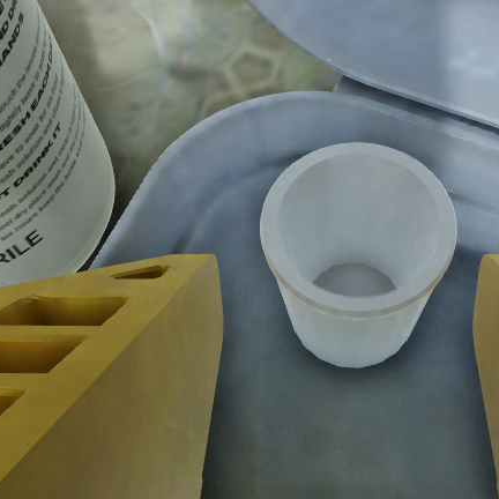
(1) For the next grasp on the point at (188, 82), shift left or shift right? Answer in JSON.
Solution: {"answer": "left"}
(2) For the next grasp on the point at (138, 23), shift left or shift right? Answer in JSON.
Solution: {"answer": "left"}
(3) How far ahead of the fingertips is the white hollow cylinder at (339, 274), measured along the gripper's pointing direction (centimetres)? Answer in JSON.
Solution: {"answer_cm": 1.8}
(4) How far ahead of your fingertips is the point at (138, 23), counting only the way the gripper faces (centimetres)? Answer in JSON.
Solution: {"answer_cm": 7.4}
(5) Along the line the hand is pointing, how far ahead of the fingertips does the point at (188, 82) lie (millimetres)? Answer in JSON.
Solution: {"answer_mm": 60}
